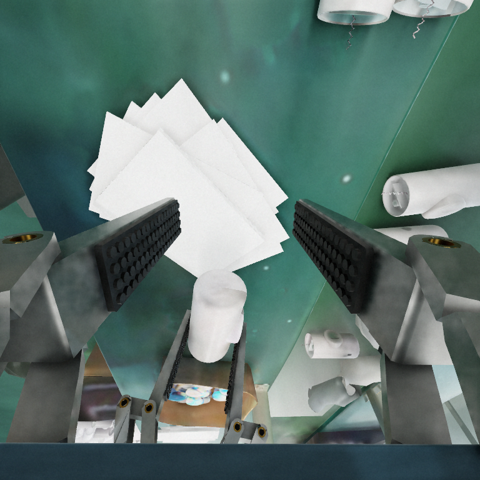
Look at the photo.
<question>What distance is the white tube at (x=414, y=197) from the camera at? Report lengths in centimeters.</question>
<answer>Approximately 22 centimeters</answer>
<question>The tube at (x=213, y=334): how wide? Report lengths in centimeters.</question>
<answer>Approximately 5 centimeters</answer>
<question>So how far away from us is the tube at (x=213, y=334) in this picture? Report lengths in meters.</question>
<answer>Approximately 0.19 meters</answer>
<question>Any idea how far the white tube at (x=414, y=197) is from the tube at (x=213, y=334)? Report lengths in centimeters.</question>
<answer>Approximately 23 centimeters</answer>
